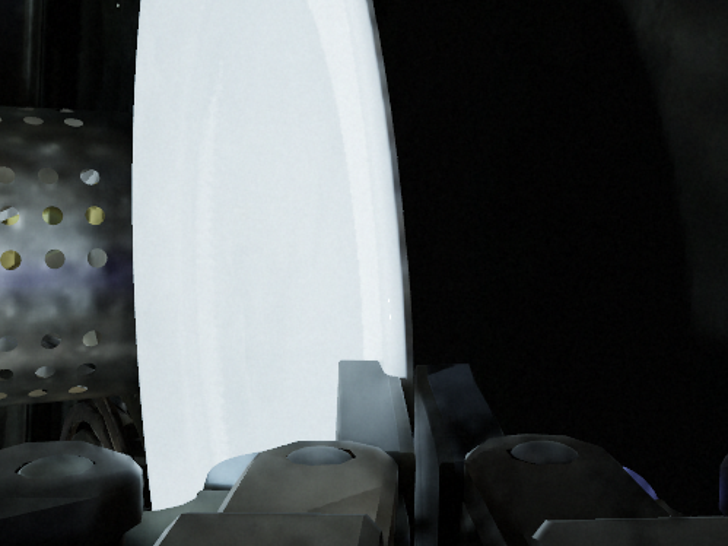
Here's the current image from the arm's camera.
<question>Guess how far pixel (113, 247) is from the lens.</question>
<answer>0.371m.</answer>
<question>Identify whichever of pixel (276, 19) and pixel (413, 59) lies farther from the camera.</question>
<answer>Pixel (413, 59).</answer>
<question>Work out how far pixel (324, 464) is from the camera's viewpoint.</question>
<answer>0.078m.</answer>
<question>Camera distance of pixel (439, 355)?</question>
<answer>0.238m.</answer>
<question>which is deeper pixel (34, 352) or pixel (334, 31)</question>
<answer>Pixel (34, 352).</answer>
